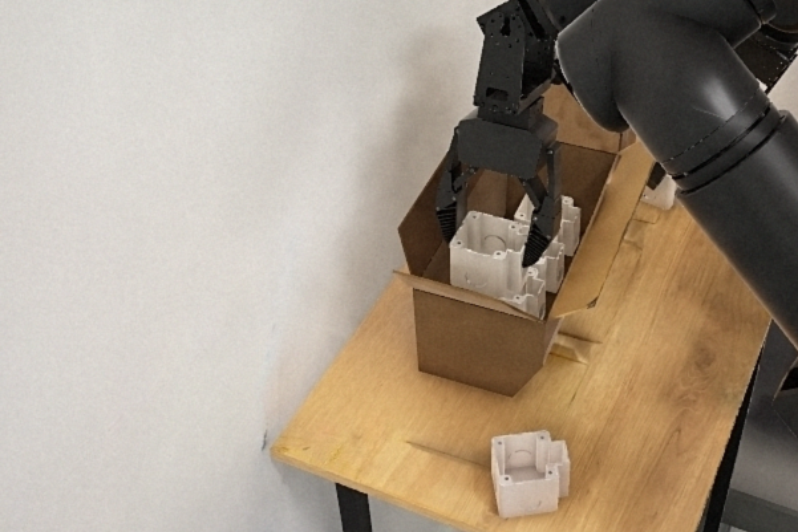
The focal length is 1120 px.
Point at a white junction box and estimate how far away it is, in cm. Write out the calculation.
Location: (491, 248)
Edges: (450, 244), (521, 263)
Span in the image = sqrt((521 - 450)^2 + (263 - 244)^2) = 73 px
Actual span ≈ 7.0 cm
Depth = focal length * actual span / span in the image = 1120 * 7.0 / 73 = 107.4 cm
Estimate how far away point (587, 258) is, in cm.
111.2
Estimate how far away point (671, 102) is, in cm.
64.5
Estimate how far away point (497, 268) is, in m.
1.063
